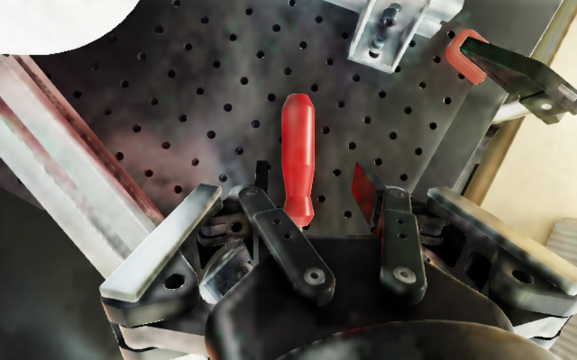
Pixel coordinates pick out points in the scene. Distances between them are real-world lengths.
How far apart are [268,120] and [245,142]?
0.03m

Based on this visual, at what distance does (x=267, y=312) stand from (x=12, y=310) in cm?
26.5

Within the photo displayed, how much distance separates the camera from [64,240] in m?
0.22

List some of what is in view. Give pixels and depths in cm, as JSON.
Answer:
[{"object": "screwdriver", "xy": [305, 147], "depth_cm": 19.5}]

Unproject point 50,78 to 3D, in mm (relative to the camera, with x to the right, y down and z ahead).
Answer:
(-180, -77, 206)

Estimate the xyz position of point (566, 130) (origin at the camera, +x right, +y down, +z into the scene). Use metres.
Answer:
(0.273, -0.049, 0.267)

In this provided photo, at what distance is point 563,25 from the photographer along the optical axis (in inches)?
10.85

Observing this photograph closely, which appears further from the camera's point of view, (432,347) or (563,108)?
(563,108)

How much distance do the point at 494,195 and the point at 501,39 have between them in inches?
5.68

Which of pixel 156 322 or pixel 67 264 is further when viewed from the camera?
pixel 67 264

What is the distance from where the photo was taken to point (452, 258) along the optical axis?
0.12 meters

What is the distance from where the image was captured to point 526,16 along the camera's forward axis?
0.25m

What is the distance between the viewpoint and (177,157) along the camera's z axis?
213 mm

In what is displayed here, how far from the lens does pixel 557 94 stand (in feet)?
0.67

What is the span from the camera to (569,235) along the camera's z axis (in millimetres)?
248

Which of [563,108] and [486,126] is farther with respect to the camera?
[486,126]

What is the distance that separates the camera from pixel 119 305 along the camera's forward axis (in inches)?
2.71

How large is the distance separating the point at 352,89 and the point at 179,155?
0.487 feet
